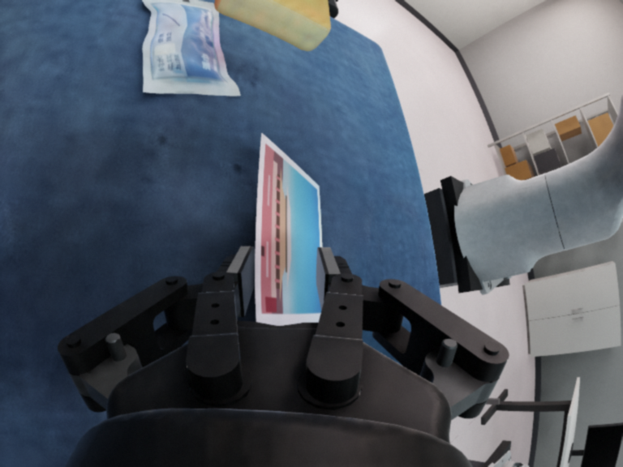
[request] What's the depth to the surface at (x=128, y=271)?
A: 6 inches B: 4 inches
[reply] A
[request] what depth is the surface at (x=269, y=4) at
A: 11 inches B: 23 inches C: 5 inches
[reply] C
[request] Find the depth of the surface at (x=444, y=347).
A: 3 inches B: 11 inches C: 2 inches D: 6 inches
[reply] A
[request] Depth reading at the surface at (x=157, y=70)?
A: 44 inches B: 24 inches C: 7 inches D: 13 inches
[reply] C
